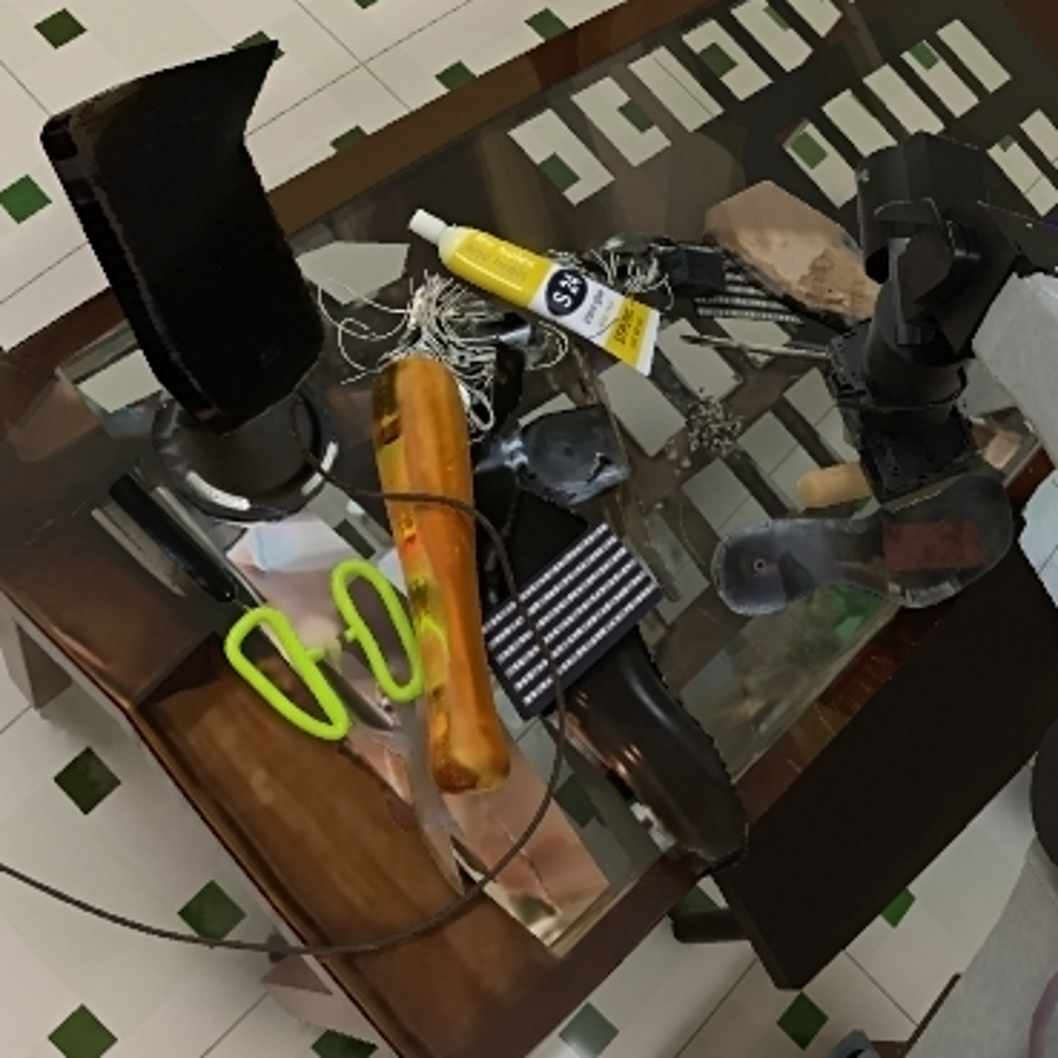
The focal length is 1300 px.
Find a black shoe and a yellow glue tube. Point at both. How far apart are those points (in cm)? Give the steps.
Black shoe: at (543, 551), depth ≈ 72.5 cm
Yellow glue tube: at (557, 305), depth ≈ 76.5 cm
Offset in the image plane ≈ 14.7 cm
Depth offset = 76.5 - 72.5 = 4.0 cm
Distance = √(offset in the image plane² + depth offset²) = √(14.7² + 4.0²) = 15.2 cm
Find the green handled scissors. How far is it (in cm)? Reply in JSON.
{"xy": [331, 692], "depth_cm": 66.4}
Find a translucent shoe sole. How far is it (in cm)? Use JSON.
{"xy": [749, 589], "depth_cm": 76.1}
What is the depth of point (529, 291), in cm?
75.9
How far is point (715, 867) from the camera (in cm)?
68.0
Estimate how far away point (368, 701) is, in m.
0.674
